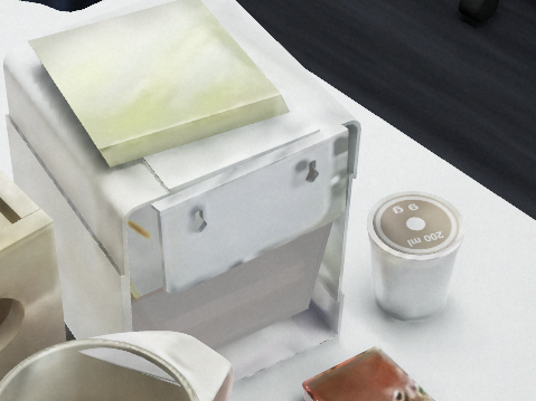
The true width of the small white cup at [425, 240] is 4.1cm.
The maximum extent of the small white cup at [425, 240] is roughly 6.4cm.
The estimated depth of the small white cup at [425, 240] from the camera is 60.7cm.
